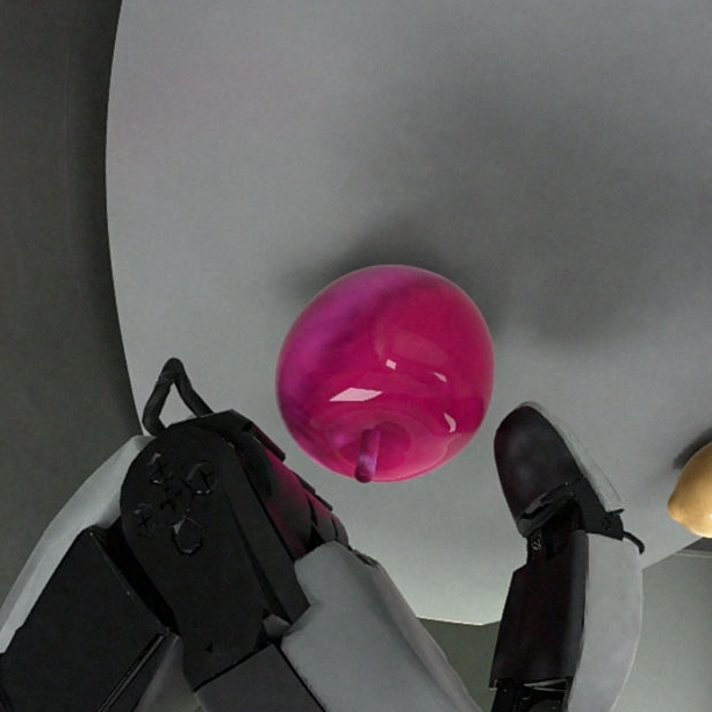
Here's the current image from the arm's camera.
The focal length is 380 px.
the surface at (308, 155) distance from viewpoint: 5.0 inches.
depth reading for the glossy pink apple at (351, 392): 4.2 inches.
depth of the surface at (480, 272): 5.7 inches.
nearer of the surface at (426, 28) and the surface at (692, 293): The surface at (426, 28).
